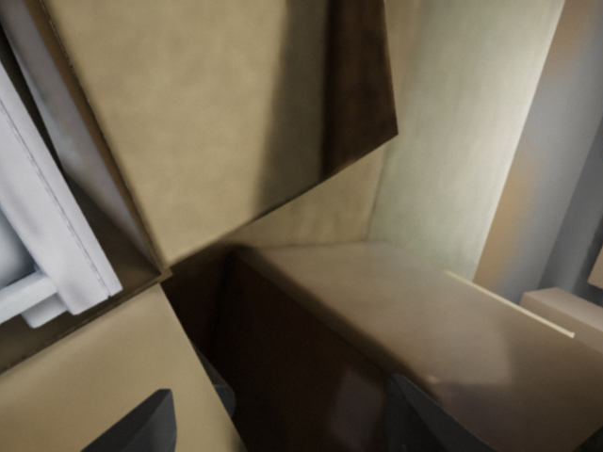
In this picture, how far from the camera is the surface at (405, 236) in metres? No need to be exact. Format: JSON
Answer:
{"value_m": 1.2}
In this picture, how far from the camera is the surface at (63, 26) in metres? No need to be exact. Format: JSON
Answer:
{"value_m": 0.2}
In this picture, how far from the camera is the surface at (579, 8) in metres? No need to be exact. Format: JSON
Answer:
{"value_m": 1.4}
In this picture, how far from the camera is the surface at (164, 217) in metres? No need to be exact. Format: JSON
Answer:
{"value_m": 0.3}
